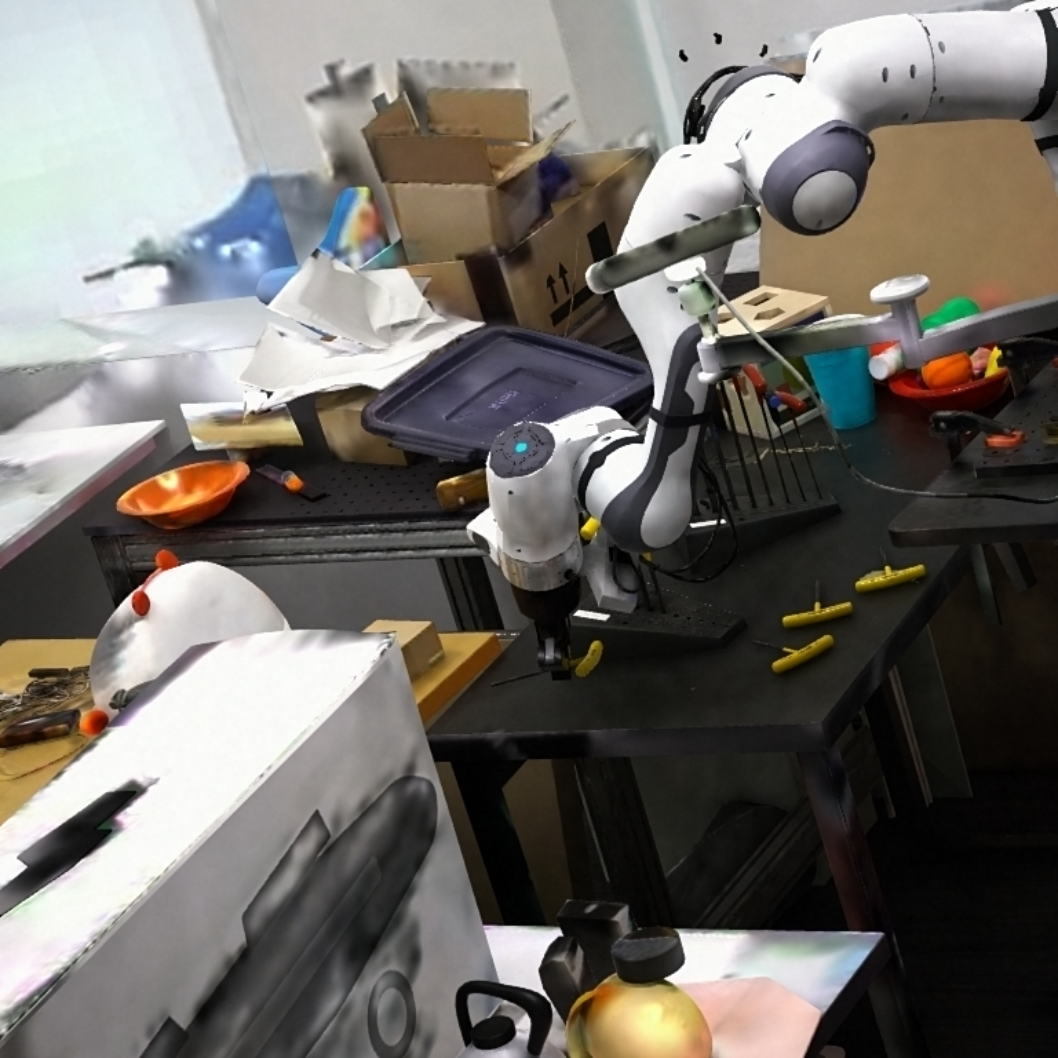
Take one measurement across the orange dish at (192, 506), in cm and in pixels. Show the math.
Physical span ≈ 15.9 cm
Opposite edges: (129, 515), (247, 475)
Apparent span = √((247 - 129)² + (515 - 475)²) = 125 px
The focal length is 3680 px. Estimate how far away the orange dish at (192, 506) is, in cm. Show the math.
Depth = focal length · physical span / apparent span = 3680 · 15.9 / 125 = 468.1 cm
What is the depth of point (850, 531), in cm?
431.3
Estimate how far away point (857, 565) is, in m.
4.21
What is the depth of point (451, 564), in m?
5.47
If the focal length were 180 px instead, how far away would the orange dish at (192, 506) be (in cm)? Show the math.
Depth = focal length · physical span / apparent span = 180 · 15.9 / 125 = 22.9 cm
